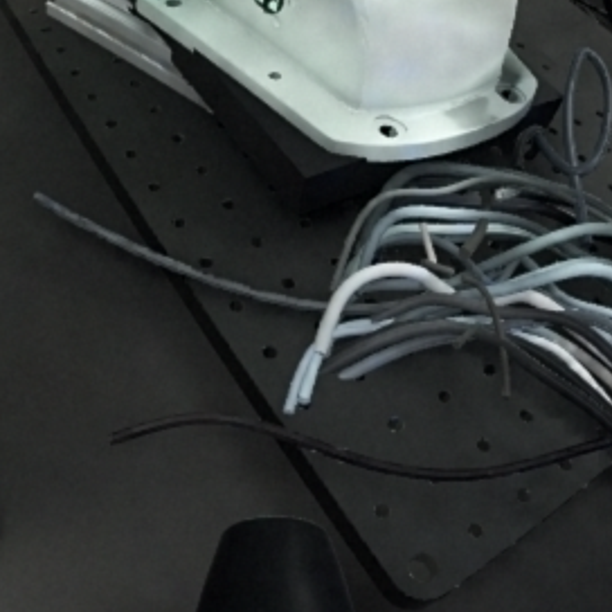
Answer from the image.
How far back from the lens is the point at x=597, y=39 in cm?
approx. 52 centimeters
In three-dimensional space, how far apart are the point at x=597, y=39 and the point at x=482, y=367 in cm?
approx. 37 centimeters
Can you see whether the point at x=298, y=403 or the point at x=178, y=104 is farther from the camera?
the point at x=178, y=104
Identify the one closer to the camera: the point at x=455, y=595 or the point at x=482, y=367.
the point at x=455, y=595
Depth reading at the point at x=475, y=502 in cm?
approx. 25 centimeters
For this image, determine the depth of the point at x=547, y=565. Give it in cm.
approx. 26 centimeters
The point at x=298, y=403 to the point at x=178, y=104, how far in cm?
approx. 18 centimeters
